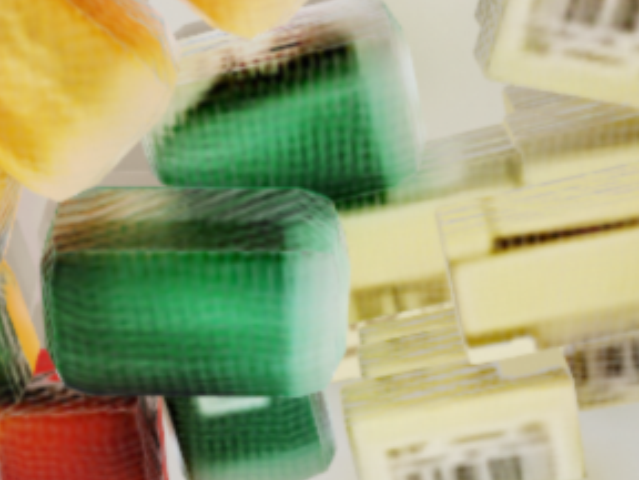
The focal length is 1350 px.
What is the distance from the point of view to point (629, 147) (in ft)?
0.620

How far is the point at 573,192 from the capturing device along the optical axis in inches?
7.28

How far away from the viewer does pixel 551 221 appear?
18.1 cm

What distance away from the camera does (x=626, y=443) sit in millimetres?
201

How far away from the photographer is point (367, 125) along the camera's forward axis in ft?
0.592

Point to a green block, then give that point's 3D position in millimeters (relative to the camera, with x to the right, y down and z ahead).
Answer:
(258, 267), at (-7, 3, 158)

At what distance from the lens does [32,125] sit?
148mm

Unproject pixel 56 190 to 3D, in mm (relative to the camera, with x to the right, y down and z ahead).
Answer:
(-30, -6, 153)

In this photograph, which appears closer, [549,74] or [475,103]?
[549,74]

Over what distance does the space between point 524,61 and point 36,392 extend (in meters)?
0.080

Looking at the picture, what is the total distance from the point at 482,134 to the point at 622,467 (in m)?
0.051

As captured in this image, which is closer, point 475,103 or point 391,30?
point 391,30

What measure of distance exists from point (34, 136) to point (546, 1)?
2.77 inches

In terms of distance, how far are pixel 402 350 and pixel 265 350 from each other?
0.149ft

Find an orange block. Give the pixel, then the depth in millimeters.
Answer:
(67,58), 145 millimeters

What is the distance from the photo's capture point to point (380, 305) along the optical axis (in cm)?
19.7

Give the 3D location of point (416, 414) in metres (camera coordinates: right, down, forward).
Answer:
(0.013, 0.024, 0.190)

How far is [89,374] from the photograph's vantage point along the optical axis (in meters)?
0.163

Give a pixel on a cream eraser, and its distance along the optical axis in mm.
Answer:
(393, 434), 191 mm
